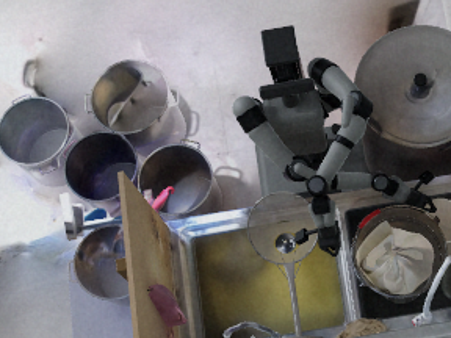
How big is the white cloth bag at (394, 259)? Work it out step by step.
Real span ≈ 23.4 cm
Endpoints: (371, 283), (419, 234)
Span in pixels = √((419 − 371)² + (283 − 234)²) = 69 px
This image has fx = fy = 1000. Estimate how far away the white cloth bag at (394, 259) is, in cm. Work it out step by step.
Distance from the camera = focal length × real span ÷ span in pixels = 1000 × 23.4 ÷ 69 = 339.1 cm
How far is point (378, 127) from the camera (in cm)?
342.1
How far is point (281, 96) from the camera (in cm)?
323.8
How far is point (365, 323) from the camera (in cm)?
341.6
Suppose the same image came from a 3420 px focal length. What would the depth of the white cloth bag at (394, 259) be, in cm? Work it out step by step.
Distance from the camera = focal length × real span ÷ span in pixels = 3420 × 23.4 ÷ 69 = 1159.8 cm
